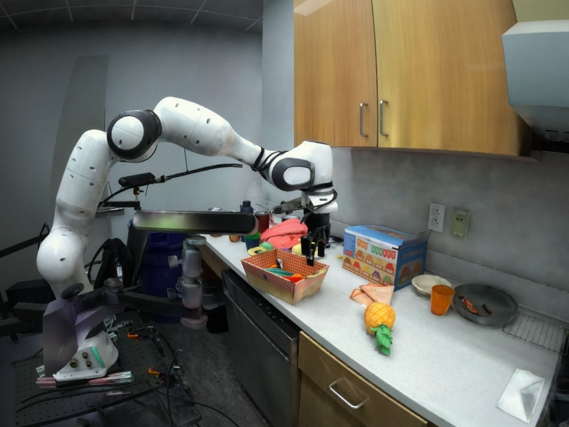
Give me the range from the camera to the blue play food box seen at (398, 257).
89.2 cm.
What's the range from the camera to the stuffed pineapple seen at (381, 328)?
63.4 cm.
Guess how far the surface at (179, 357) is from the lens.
169.5 cm.
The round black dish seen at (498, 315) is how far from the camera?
67.5 cm.
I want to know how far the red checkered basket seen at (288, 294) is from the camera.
84.5 cm.
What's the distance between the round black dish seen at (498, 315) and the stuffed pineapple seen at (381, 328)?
45.0 cm.
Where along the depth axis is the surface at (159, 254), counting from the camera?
192.3 cm.
